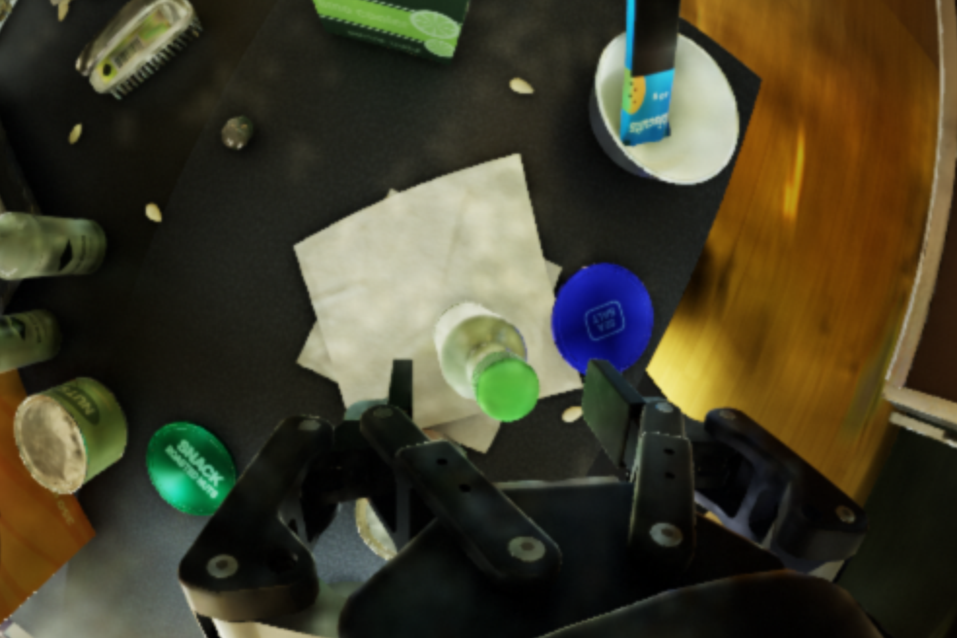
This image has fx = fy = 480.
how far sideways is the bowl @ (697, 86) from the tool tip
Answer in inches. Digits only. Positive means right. 7
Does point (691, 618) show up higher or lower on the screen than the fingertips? lower
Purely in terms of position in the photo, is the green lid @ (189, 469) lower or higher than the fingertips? lower
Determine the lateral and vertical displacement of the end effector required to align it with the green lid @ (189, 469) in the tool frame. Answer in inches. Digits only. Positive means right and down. -9, 6
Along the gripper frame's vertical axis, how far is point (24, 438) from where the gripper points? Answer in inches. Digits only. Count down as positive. 4
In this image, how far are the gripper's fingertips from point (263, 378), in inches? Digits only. 9
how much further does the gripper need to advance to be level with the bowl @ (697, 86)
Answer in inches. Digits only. 7
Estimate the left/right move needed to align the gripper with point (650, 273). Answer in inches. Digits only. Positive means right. 6
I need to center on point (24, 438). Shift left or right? left
